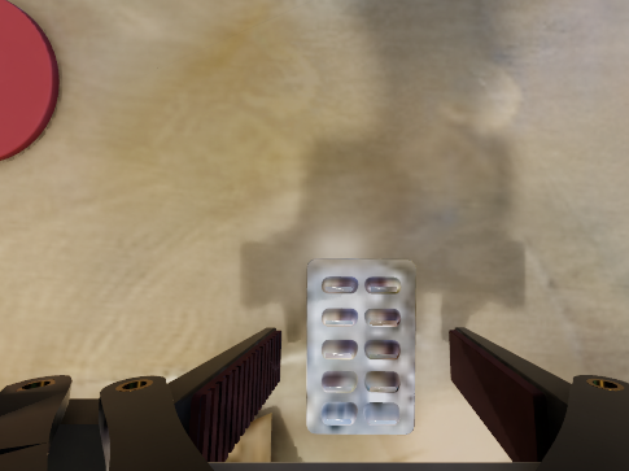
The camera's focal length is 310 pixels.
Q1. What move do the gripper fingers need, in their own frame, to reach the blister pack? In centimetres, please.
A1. left 0.7 centimetres, then down 1.7 centimetres, then forward 2.3 centimetres

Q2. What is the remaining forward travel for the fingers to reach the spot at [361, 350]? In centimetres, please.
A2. 2.2 centimetres

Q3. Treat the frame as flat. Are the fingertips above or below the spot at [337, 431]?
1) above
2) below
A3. 1)

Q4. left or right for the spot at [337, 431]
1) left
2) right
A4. 1)

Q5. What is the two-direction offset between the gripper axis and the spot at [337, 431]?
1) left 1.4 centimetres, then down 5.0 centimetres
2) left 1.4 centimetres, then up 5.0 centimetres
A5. 1)

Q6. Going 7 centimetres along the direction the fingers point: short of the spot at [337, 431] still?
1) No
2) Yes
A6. 1)

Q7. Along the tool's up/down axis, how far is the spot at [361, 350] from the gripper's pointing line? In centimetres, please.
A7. down 0.6 centimetres

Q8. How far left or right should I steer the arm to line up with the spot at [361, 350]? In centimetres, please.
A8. left 0.2 centimetres

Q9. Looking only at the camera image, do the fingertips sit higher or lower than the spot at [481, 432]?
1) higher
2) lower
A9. 1)

